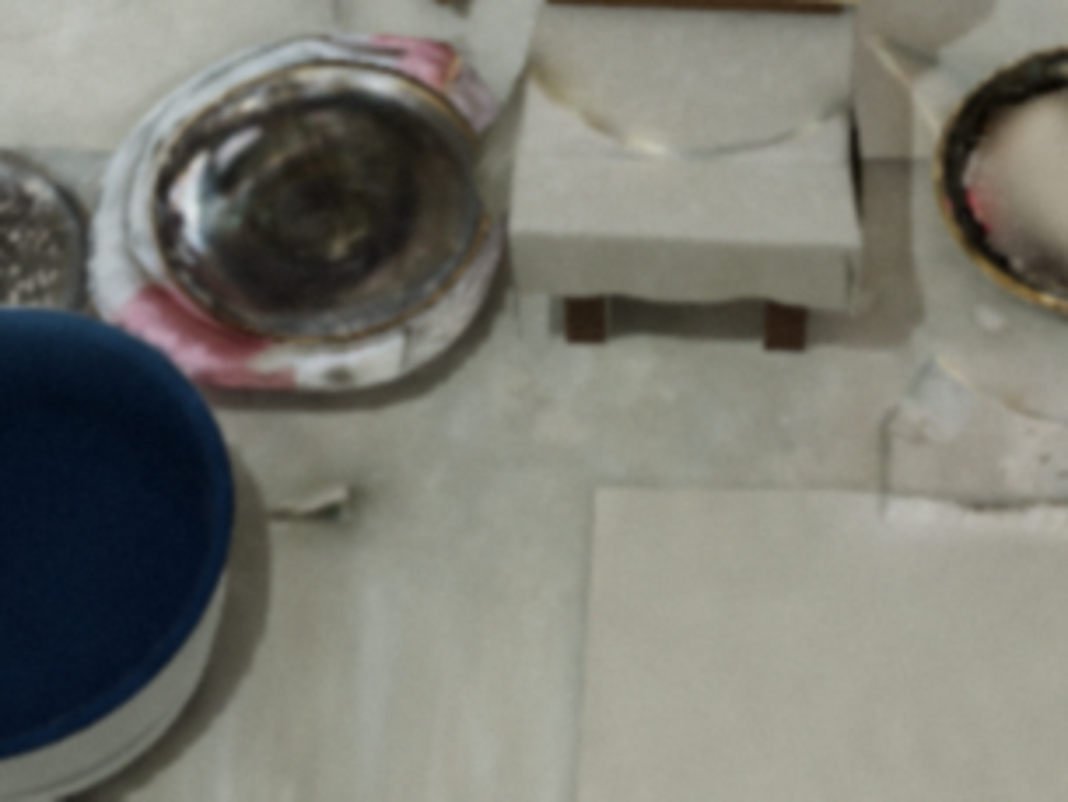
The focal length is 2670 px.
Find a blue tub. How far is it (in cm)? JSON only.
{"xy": [54, 520], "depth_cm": 244.0}
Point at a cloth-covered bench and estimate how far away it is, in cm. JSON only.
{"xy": [576, 162], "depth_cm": 236.6}
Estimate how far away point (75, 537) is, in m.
2.430
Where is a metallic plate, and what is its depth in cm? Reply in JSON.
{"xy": [313, 229], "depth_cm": 255.1}
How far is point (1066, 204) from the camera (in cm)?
262.9
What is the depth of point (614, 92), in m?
2.414
